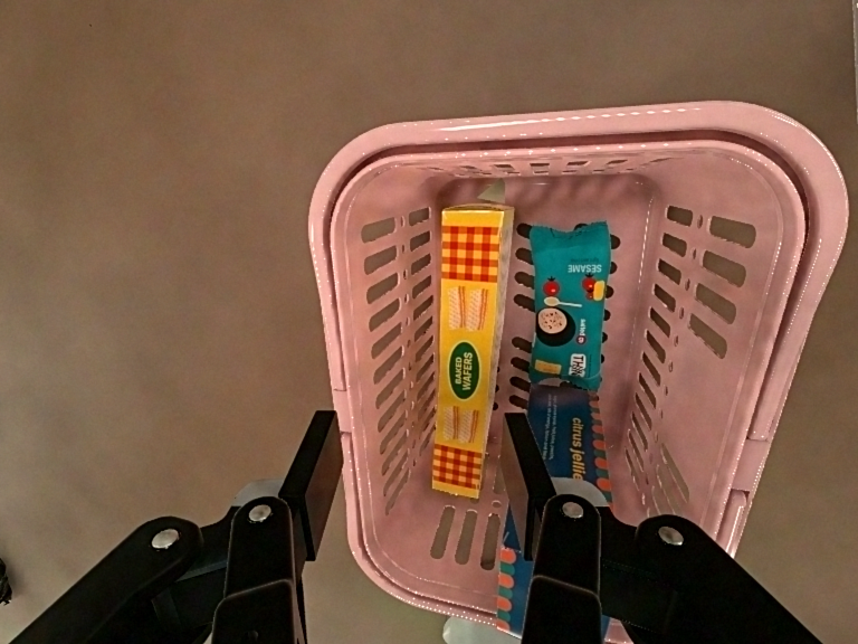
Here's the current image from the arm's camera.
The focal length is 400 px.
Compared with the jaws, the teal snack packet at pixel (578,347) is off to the right.
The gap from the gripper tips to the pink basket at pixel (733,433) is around 13.7 centimeters.
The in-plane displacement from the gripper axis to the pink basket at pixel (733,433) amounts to 13.3 centimeters to the right and 2.0 centimeters down.
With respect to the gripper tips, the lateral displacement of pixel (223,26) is 15.9 centimeters to the left.
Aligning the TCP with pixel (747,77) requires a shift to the right.
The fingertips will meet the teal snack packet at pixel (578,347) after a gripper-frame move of 10.9 centimeters to the right, 3.1 centimeters down and 14.6 centimeters forward.
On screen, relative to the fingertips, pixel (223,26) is higher.
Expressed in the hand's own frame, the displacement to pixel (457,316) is 2.0 centimeters to the right, 0.2 centimeters up and 11.7 centimeters forward.
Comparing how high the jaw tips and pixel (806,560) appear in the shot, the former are higher.
